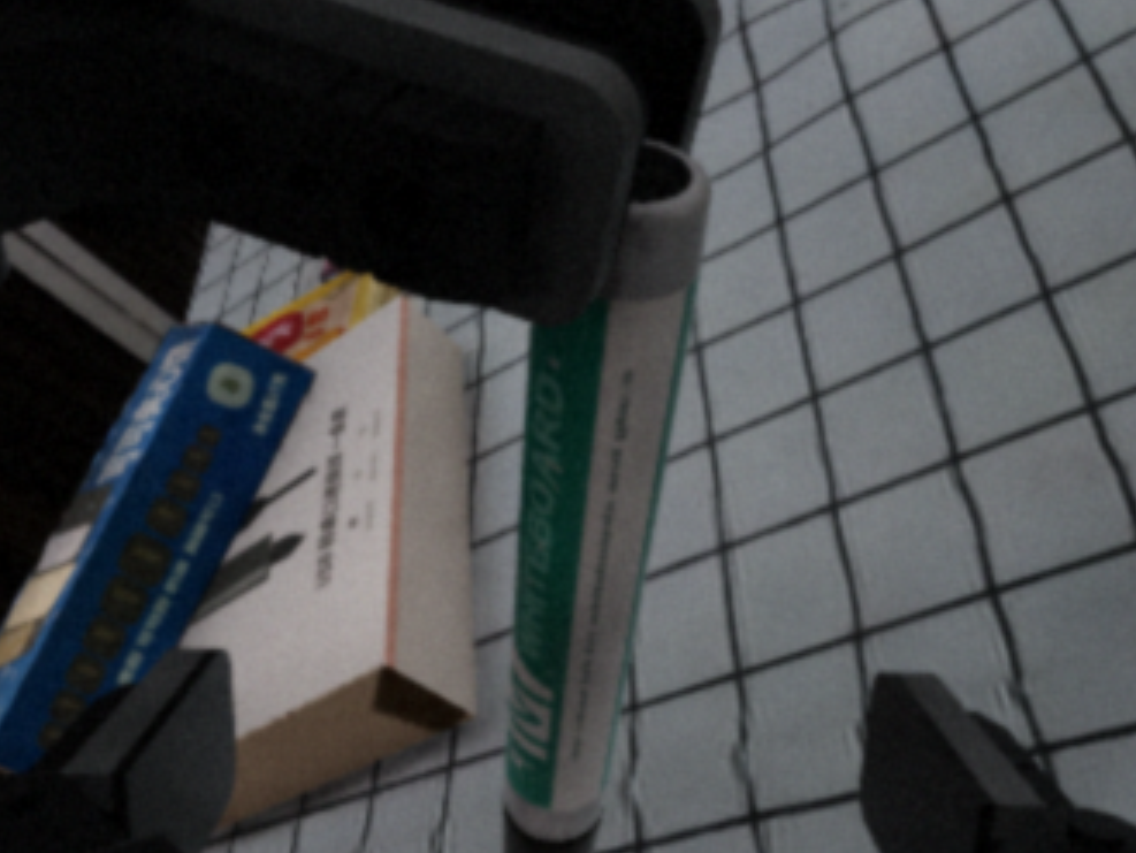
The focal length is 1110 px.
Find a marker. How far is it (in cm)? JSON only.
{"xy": [578, 405], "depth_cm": 10.8}
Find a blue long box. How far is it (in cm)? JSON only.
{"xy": [195, 471], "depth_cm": 47.0}
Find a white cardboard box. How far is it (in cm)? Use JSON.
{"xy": [343, 626], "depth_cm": 39.4}
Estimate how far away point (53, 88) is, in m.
0.08
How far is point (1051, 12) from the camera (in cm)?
40.2
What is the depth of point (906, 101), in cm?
42.5
